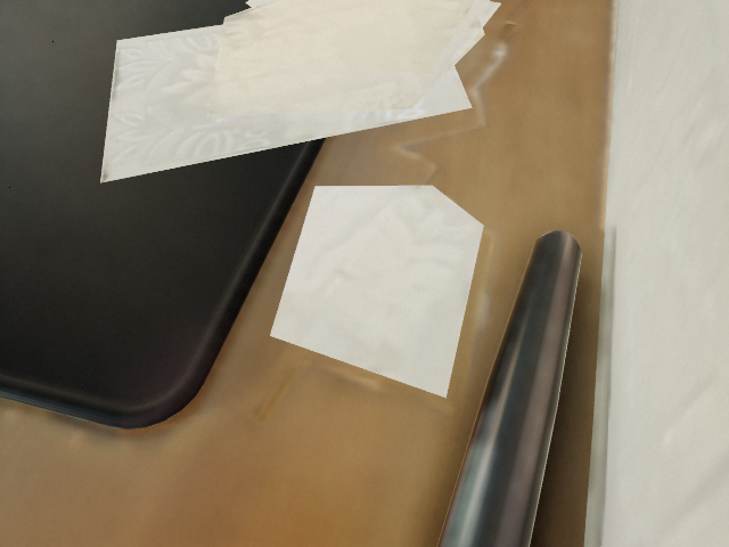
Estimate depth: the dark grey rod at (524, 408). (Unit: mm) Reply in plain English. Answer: Estimated at 108 mm.
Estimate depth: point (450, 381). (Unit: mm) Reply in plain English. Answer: Estimated at 129 mm.
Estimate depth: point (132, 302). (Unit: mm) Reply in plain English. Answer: Estimated at 143 mm.
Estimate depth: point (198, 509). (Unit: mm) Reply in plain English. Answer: Estimated at 114 mm.
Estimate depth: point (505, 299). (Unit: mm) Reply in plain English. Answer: Estimated at 141 mm.
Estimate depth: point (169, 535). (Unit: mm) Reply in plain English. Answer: Estimated at 112 mm.
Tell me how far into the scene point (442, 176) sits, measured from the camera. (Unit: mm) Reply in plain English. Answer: Estimated at 168 mm.
